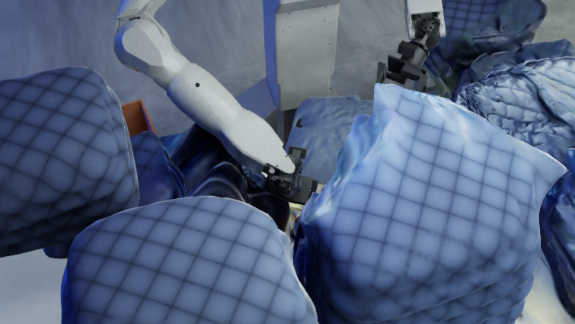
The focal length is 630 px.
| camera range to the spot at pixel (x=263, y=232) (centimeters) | 105.2 |
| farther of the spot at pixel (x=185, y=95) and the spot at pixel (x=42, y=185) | spot at pixel (x=185, y=95) |
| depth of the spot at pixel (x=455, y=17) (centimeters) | 232.9 |
